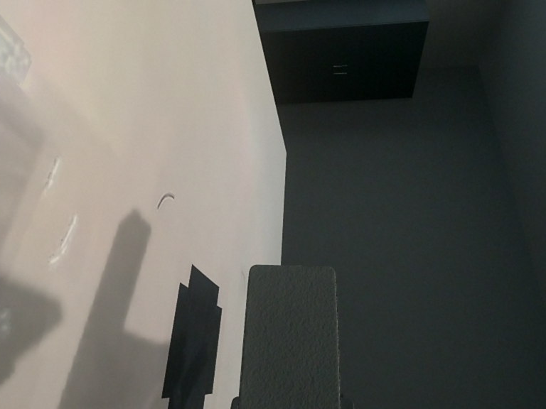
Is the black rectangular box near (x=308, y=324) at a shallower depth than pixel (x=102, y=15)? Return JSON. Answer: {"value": true}
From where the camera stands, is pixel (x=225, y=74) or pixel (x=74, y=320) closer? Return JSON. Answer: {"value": "pixel (x=74, y=320)"}
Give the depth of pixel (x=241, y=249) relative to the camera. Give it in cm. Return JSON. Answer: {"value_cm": 61.9}
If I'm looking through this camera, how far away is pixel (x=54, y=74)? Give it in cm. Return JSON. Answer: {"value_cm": 22.1}
